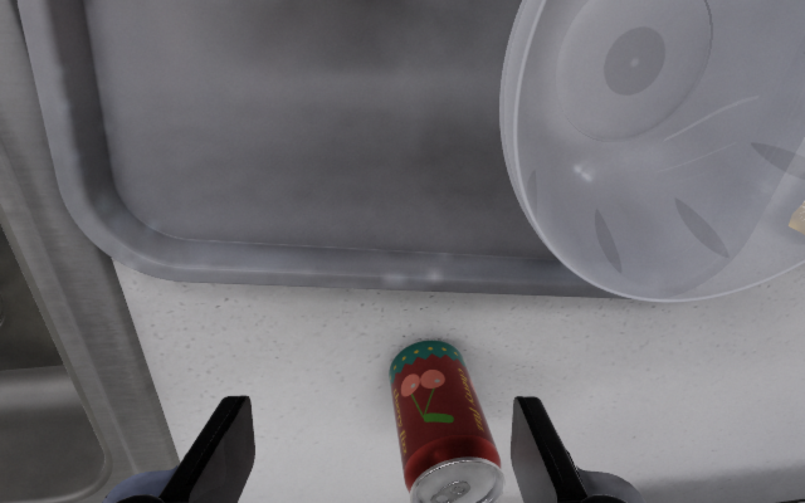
- How far should I advance the hand so its fingertips are level with the red soda can? Report lengths in cm. Answer in a sentence.
- Depth-wise, along the approach, the red soda can lies in front of the fingers by 10 cm.
- Is pixel (199, 181) at a distance of less than 8.8 cm from the tips of the gripper fingers?
- No.
- In this image, is pixel (505, 254) less than 8 cm from the tips of the fingers?
- No.
- how far left-right is the red soda can relative to the hand
Report lengths in cm. Answer in a sentence.
- The left/right gap between the gripper fingers and the red soda can measures 2 cm to the right.
- Sideways move to line up with pixel (169, 464), please. Report lengths in cm. Answer in a sentence.
- Relative to the jaws, the side-to-side position of pixel (169, 464) is 17 cm to the left.
